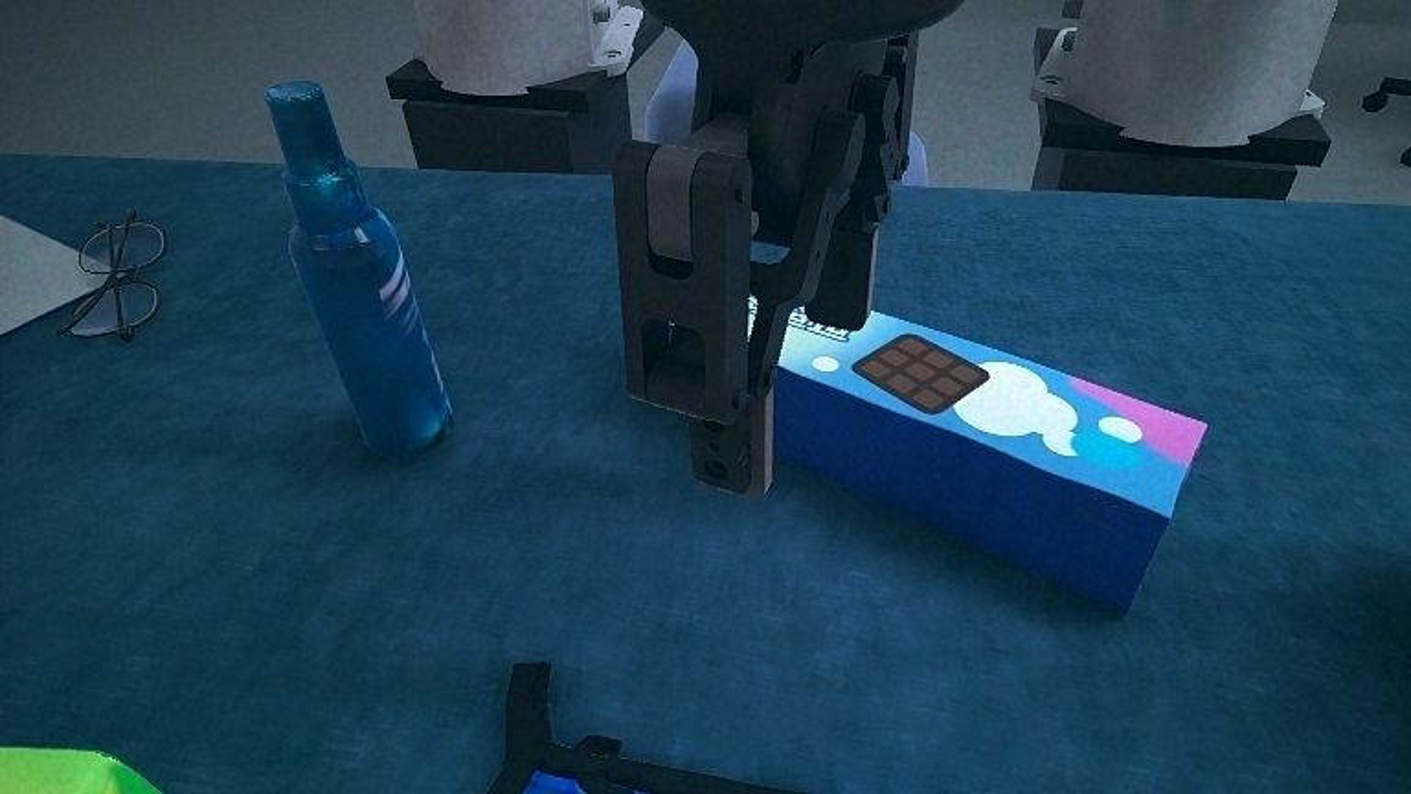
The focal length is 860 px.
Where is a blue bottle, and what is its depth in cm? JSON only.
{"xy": [372, 339], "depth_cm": 32.5}
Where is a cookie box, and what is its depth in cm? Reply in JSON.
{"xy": [875, 416], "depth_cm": 31.3}
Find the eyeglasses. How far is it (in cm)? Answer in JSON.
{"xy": [122, 307], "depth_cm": 45.8}
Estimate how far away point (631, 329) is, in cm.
18.2
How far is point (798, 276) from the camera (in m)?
0.195
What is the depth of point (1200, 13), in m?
0.517
